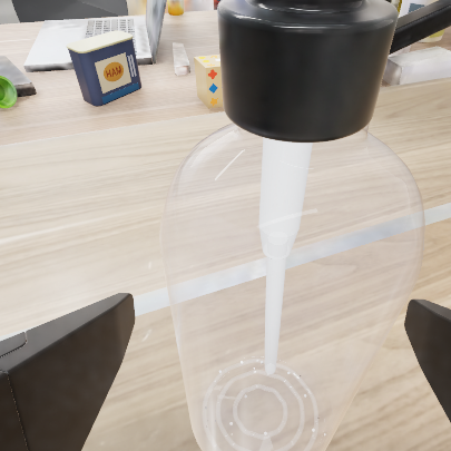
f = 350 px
Please report the distance between the lens and the dispenser bottle seen at (305, 305). Use a full sentence.
=> The range from the camera to the dispenser bottle seen at (305, 305) is 71 mm.
Width of the dark blue tin seen at (113, 79) please. Use a full sentence.
=> The true width of the dark blue tin seen at (113, 79) is 98 mm.
How far back from the lens is the dark blue tin seen at (113, 79)? Use a full sentence.
=> The depth of the dark blue tin seen at (113, 79) is 541 mm.
